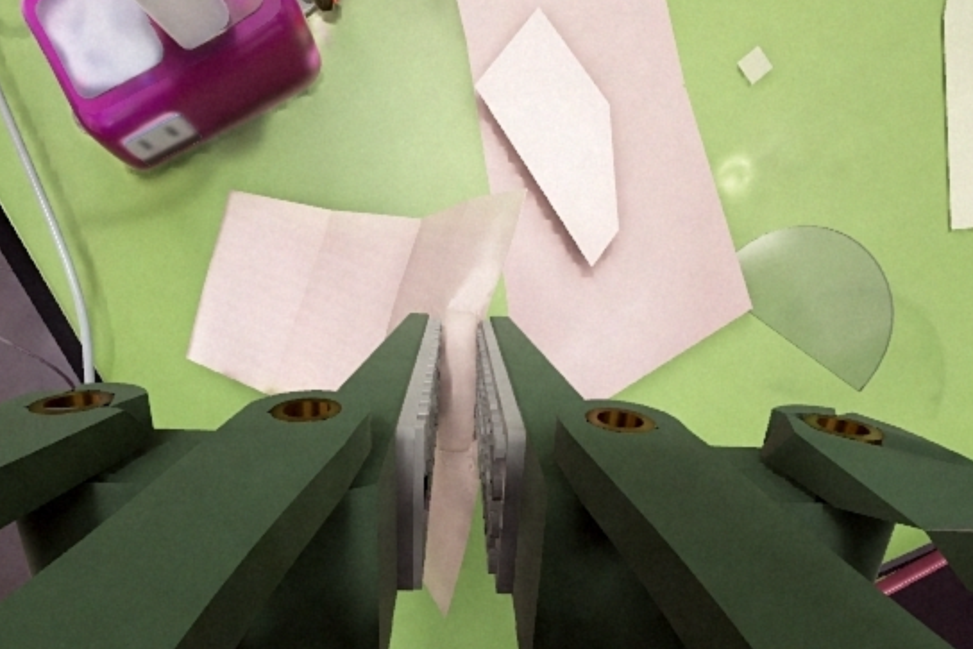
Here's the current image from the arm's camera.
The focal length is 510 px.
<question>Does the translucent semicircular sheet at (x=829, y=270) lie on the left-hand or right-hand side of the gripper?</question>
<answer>right</answer>
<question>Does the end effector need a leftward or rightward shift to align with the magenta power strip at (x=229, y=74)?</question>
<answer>left</answer>
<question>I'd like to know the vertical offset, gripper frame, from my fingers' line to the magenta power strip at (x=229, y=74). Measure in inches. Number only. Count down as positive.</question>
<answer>-3.5</answer>
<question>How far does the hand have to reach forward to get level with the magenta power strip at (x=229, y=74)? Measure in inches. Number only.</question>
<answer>4.7</answer>
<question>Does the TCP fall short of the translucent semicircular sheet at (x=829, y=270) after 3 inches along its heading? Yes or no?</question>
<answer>yes</answer>
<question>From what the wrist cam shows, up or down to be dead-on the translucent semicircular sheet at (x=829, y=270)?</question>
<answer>up</answer>
